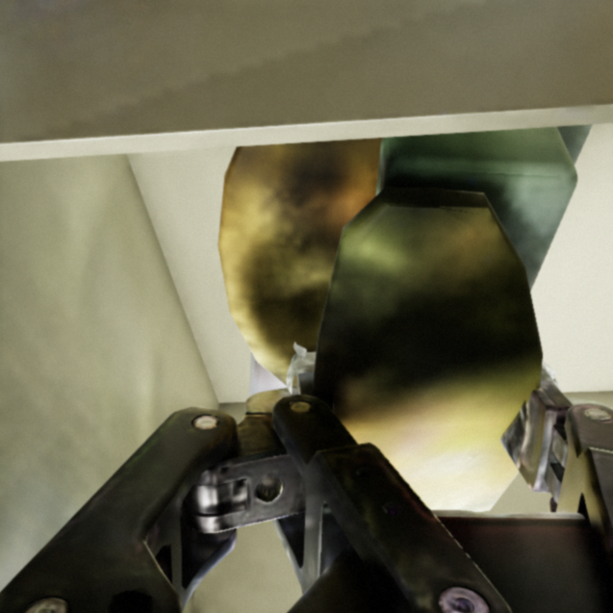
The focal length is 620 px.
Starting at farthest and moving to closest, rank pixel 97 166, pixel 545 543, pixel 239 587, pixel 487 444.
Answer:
pixel 239 587, pixel 97 166, pixel 487 444, pixel 545 543

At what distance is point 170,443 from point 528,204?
78 millimetres

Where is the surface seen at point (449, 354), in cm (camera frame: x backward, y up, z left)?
(-12.7, -1.0, -2.9)

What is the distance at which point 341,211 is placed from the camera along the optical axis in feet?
0.411

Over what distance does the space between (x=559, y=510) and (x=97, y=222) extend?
0.595 feet

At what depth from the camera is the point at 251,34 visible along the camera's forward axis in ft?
0.210

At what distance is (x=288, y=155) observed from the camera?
0.117 metres

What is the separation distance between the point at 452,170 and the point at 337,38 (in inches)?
2.06

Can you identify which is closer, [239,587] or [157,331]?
[157,331]

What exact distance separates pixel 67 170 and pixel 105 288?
47 millimetres

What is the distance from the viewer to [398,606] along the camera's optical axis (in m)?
0.074

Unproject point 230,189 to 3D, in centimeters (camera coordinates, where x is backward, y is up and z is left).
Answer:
(-12.1, 2.3, 1.5)

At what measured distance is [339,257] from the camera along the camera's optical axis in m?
0.109

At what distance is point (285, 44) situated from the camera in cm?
6.2

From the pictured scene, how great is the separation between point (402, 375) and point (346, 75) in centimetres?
8.3

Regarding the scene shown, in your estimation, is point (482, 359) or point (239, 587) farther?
point (239, 587)

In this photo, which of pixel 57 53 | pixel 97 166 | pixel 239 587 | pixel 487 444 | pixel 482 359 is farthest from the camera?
pixel 239 587

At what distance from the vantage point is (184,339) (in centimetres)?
33.7

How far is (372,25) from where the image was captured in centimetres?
6.3

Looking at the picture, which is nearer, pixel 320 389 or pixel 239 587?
pixel 320 389

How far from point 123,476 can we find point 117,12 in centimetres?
6.8

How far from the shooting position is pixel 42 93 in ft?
0.196

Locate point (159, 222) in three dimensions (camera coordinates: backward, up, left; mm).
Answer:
(-289, 39, 69)
